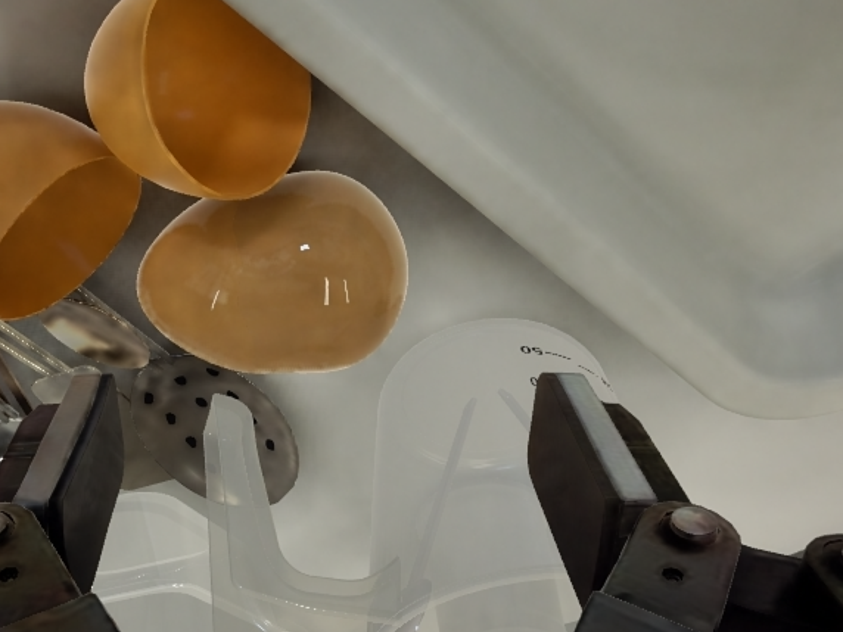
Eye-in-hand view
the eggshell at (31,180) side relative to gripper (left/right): Left
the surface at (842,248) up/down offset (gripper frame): 0.003 m up
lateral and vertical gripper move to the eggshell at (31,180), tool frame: 0.056 m to the left, 0.033 m up
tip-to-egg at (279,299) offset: 0.009 m to the left, 0.008 m up, 0.022 m forward
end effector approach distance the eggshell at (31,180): 0.022 m
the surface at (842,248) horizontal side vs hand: Right
